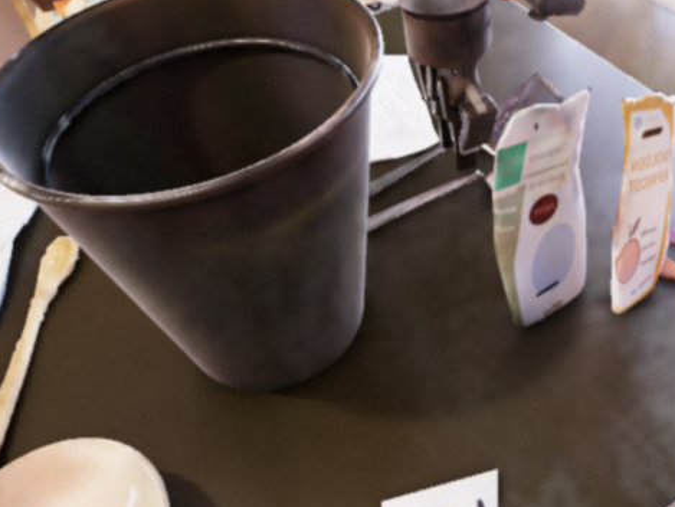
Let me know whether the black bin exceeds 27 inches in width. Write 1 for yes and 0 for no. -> 0
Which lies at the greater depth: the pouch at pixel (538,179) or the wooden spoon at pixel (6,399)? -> the wooden spoon
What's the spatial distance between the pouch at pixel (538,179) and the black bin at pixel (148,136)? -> approximately 13.1 inches
